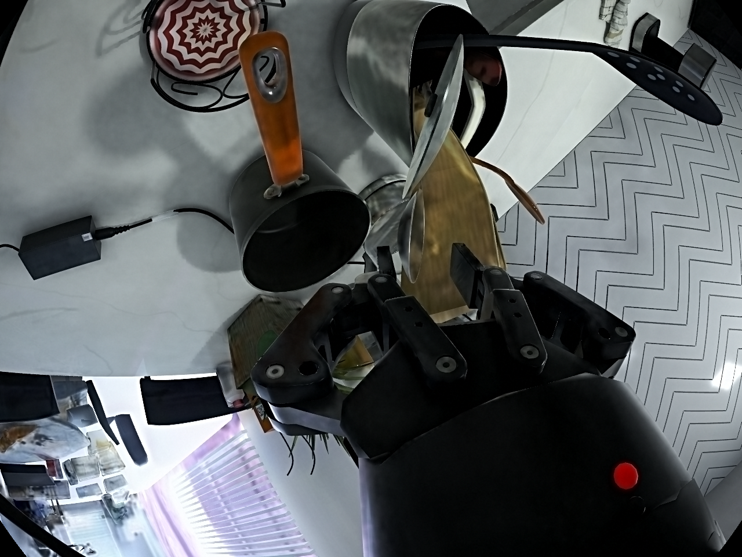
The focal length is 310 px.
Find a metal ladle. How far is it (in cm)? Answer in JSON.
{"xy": [411, 218], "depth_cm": 19.2}
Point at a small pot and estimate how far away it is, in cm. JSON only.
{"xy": [298, 206], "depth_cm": 44.6}
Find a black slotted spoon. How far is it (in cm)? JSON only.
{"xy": [635, 64], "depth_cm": 13.3}
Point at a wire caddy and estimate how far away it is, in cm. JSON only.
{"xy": [146, 25], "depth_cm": 11.0}
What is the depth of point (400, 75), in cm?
19.8
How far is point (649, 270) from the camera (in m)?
0.675
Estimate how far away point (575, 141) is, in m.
0.795
